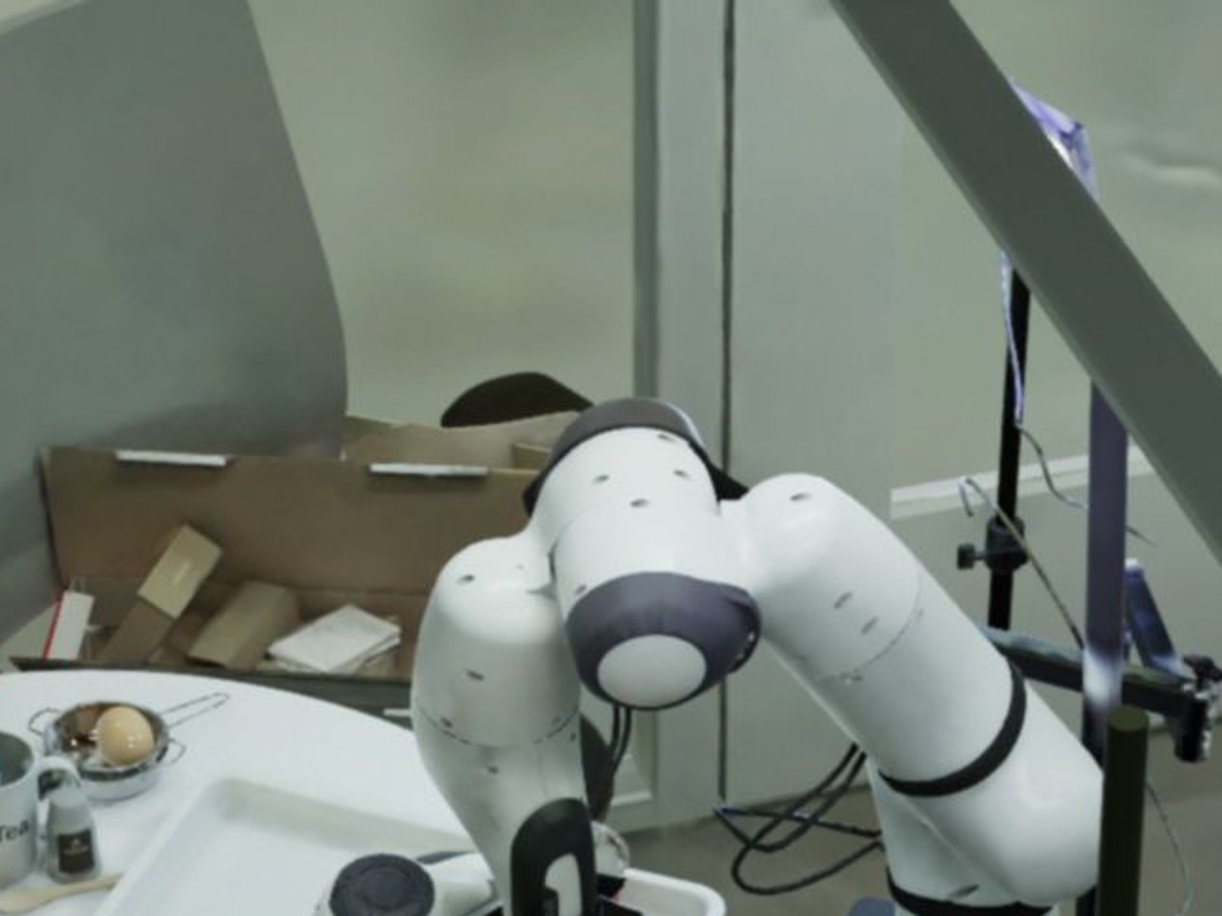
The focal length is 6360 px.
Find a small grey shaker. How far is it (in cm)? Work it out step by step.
Position in the image: (73, 850)
Edges: (73, 786), (73, 883)
Size in the image = 883 - 786 = 97 px
True size: about 7.7 cm
Depth = focal length * true size / size in the image = 6360 * 7.7 / 97 = 504.9 cm
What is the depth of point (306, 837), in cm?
499.9
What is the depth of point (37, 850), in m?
4.964
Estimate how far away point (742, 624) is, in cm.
399.6
